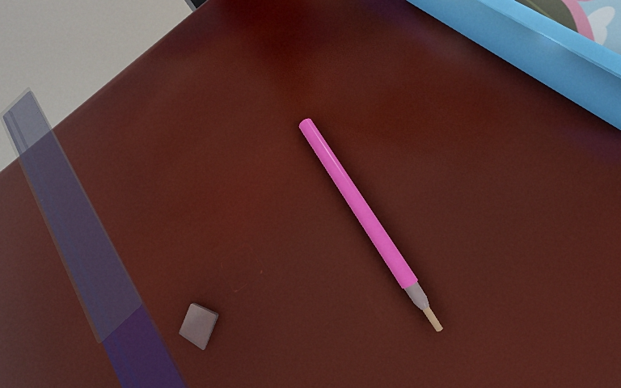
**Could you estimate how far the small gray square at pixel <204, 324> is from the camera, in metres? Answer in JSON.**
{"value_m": 0.118}

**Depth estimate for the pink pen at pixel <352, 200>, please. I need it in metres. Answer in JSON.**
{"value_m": 0.110}

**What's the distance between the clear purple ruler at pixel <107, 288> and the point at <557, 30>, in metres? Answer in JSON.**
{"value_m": 0.238}

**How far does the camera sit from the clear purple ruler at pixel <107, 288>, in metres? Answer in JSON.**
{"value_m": 0.132}

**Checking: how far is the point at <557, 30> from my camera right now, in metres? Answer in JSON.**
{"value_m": 0.096}

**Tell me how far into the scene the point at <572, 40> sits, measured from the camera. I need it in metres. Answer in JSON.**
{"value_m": 0.094}

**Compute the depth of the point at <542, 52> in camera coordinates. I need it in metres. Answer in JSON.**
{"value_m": 0.101}

